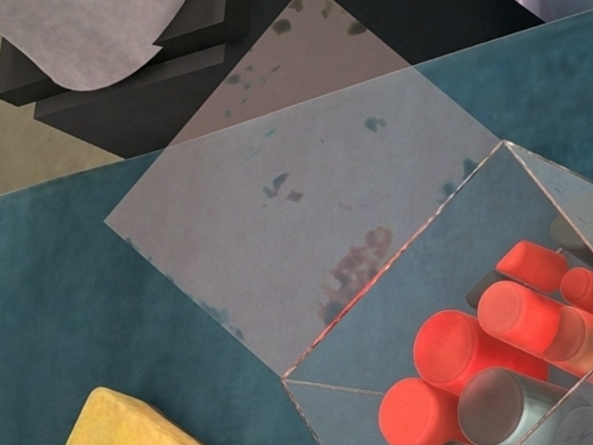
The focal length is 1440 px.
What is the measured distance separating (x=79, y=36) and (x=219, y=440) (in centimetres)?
20.8

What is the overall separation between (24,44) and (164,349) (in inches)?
6.73

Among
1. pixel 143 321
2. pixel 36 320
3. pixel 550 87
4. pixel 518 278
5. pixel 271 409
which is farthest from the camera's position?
pixel 36 320

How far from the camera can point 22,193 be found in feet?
2.451

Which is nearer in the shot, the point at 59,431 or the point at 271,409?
the point at 271,409

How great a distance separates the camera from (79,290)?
692mm

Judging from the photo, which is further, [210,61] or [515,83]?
[210,61]

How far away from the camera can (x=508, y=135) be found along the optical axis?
0.549 m

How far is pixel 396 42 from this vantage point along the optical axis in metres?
0.785

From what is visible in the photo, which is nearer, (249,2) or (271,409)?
(271,409)

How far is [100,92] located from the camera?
732 mm

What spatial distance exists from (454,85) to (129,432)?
19.3 centimetres

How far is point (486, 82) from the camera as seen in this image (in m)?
0.564

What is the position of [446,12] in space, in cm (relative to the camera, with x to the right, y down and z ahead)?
(8.6, -12.1, 82.7)

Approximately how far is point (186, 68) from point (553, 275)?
0.252 metres

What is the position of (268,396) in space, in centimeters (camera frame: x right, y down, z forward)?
(-1.1, 7.1, 59.0)

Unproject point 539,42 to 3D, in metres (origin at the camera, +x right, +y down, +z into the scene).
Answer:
(0.093, -0.069, 0.552)

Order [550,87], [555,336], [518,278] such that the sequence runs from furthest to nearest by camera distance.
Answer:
[550,87] > [518,278] > [555,336]

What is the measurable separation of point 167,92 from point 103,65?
0.037 metres

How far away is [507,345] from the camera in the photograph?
1.604ft

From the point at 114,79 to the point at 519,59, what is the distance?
0.229 metres

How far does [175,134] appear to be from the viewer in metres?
0.768

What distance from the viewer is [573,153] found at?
52.7 cm
